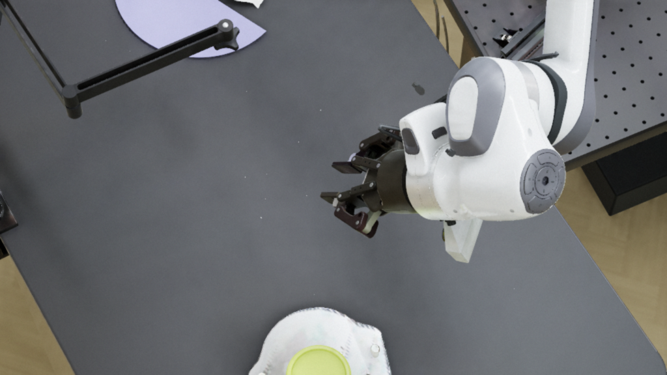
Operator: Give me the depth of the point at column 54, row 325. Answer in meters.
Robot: Roughly 2.4 m
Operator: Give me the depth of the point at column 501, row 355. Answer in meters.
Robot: Roughly 2.4 m
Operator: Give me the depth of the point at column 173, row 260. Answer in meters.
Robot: Roughly 2.4 m
